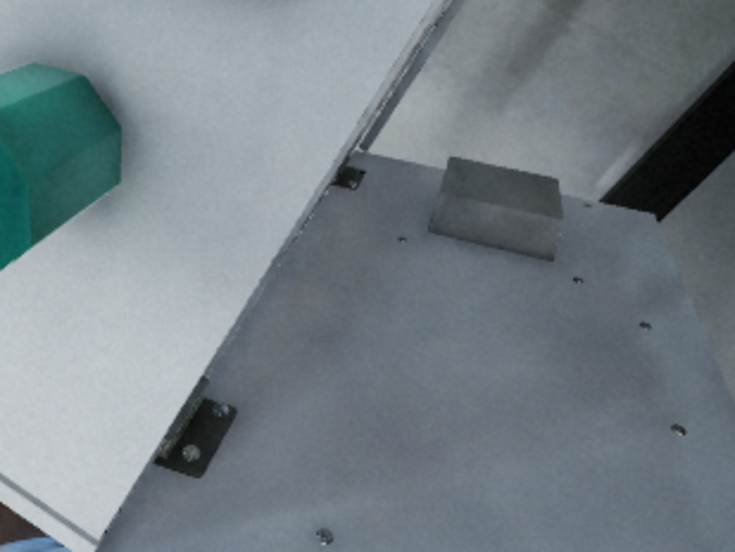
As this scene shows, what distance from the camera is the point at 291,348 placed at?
0.37 metres

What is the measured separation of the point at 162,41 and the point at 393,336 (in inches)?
10.49

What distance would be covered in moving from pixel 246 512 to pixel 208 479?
0.84 inches

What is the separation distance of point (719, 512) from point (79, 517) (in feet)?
0.85

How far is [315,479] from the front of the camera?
30.1 cm

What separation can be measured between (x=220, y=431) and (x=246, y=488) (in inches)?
1.24

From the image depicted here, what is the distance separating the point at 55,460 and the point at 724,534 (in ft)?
0.86

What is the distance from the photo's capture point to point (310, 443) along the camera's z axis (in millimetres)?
318

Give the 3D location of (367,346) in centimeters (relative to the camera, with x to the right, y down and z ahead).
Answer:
(-0.4, 3.5, 38.9)

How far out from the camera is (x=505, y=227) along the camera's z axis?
0.51 metres

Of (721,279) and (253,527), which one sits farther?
(721,279)

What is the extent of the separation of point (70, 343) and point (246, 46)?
10.5 centimetres

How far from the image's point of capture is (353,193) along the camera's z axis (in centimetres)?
56.0

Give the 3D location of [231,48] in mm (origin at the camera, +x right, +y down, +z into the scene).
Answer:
(-31, -51, 154)

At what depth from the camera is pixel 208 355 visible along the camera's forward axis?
195 millimetres

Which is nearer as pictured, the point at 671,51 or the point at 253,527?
the point at 253,527

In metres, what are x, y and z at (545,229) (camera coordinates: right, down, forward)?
(0.114, -0.034, 0.508)

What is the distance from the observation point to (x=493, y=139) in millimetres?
990

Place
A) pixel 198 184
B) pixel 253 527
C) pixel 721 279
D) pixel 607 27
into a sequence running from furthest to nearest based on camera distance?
pixel 721 279
pixel 607 27
pixel 253 527
pixel 198 184

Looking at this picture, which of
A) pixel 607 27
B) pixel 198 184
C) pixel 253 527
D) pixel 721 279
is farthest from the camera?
pixel 721 279

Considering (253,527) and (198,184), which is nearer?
(198,184)

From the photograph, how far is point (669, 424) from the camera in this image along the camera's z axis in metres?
0.38

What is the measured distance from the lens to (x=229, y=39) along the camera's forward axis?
15.3 centimetres
